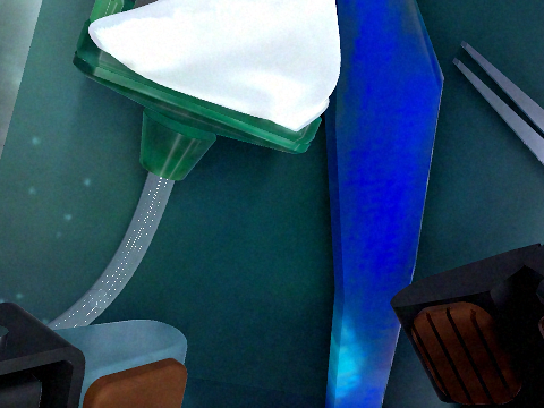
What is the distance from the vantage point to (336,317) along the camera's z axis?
17.2 cm

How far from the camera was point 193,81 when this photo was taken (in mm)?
106

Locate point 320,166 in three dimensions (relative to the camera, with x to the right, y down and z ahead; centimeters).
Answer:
(1.1, -0.9, 15.5)

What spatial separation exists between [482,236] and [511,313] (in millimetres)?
74

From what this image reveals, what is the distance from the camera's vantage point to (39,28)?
0.435ft

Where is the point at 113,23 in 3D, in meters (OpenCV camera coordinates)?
(-0.023, -0.026, 0.098)

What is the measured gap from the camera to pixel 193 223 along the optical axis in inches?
6.19

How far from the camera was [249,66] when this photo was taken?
0.103 meters

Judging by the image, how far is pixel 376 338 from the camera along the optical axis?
172 mm

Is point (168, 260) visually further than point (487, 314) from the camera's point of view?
Yes

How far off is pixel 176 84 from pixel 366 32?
0.047 meters

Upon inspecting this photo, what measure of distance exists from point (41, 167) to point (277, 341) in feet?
0.243

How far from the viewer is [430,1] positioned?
14.2cm

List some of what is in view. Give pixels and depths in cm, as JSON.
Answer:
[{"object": "hose", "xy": [108, 286], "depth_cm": 13.9}]

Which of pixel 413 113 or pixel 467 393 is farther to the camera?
pixel 413 113

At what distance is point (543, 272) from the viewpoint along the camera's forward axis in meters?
0.094

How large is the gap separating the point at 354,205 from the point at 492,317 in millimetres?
57

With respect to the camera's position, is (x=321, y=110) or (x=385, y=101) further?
(x=385, y=101)
